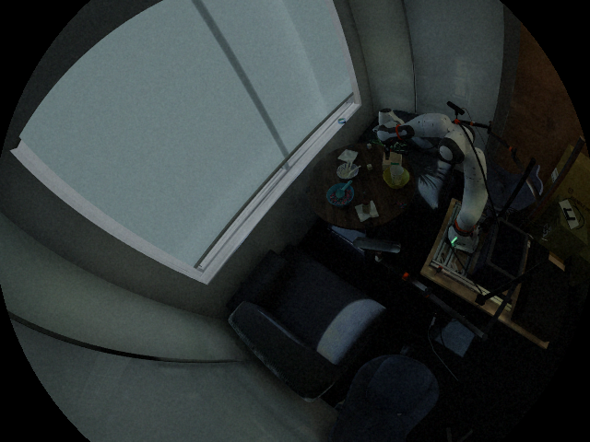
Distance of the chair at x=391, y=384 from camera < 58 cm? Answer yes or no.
no

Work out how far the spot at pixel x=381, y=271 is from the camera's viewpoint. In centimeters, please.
196.9 cm

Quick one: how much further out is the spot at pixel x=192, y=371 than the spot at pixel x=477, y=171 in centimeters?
28.1 cm

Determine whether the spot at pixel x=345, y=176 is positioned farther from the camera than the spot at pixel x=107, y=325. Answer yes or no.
yes

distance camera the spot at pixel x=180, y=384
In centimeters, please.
69.9 cm

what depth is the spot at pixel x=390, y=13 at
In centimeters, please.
113.5 cm

